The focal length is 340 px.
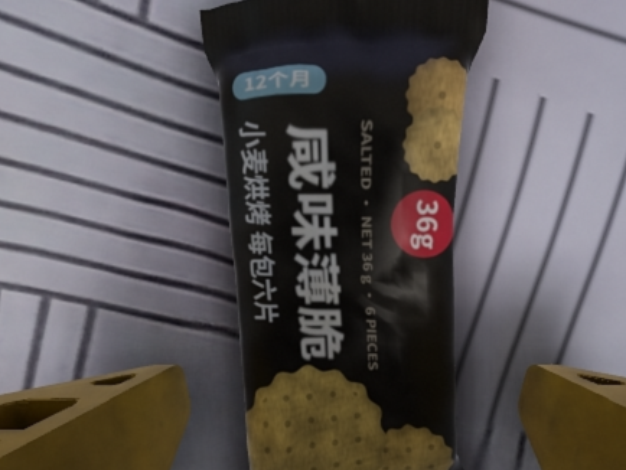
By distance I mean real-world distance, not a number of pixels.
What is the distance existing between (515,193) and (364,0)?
0.059m

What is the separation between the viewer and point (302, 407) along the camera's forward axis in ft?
0.246

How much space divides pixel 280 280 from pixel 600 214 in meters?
0.087

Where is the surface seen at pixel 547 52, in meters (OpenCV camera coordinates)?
(0.062, -0.047, 0.090)

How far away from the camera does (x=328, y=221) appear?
77mm

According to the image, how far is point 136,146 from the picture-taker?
9.7 cm

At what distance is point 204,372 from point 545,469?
0.280 feet

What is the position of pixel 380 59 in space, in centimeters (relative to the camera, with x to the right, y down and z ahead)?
(1.5, -3.6, 7.6)

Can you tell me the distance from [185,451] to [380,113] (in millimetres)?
102

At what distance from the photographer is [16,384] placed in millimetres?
93

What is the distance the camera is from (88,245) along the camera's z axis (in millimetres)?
96

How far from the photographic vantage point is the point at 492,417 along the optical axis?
86mm

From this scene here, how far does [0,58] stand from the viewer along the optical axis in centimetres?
9.1

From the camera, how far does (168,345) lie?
0.311 ft

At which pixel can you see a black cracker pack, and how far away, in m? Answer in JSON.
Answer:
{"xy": [333, 404], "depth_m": 0.075}
